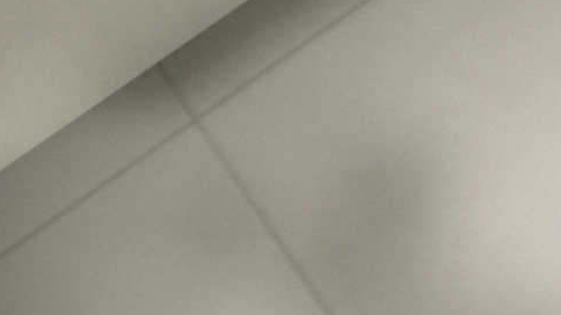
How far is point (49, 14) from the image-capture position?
3.639 feet

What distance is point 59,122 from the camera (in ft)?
4.189

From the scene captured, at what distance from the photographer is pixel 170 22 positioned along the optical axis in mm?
1238

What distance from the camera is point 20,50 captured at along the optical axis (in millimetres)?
1130

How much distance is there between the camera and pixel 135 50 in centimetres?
124.3
